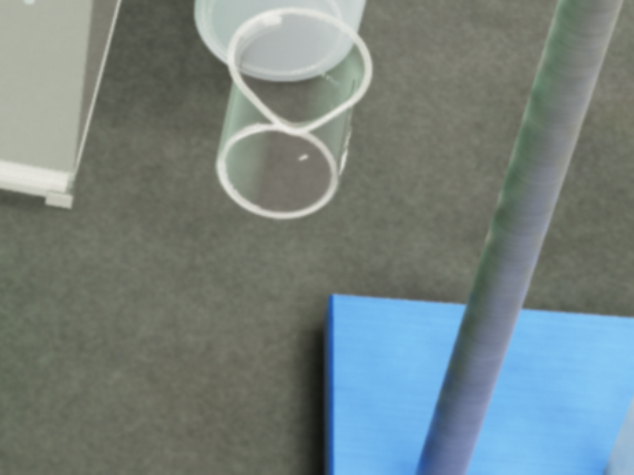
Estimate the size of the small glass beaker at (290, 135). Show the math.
Real span ≈ 5.8 cm
Endpoints: (281, 218), (305, 8)
Apparent span = √((305 − 281)² + (218 − 8)²) = 211 px
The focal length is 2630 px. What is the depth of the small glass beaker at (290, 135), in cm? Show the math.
Depth = focal length × real span / apparent span = 2630 × 5.8 / 211 = 72.3 cm
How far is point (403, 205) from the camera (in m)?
0.733
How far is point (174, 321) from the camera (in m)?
0.694
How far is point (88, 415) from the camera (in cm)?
67.0
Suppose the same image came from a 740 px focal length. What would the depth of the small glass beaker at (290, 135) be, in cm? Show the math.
Depth = focal length × real span / apparent span = 740 × 5.8 / 211 = 20.3 cm
